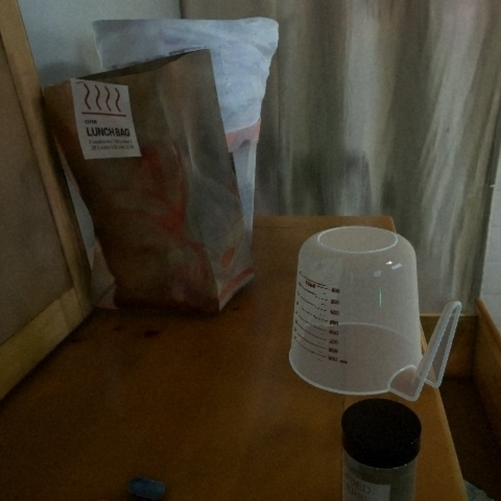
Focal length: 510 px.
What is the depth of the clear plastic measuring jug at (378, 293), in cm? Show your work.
Physical size ≈ 15.0 cm
Endpoints: (368, 394), (385, 229)
Size in the image = √((385 - 368)² + (394 - 229)²) = 166 px
Distance from the camera = focal length · physical size / size in the image = 510 · 15.0 / 166 = 46.1 cm
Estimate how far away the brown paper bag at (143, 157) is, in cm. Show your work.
Physical size ≈ 27.8 cm
Endpoints: (124, 67), (177, 309)
Size in the image = √((177 - 124)² + (309 - 67)²) = 248 px
Distance from the camera = focal length · physical size / size in the image = 510 · 27.8 / 248 = 57.2 cm
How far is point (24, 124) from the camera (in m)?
0.517
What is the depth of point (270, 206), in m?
1.478
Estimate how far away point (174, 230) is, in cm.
55.4
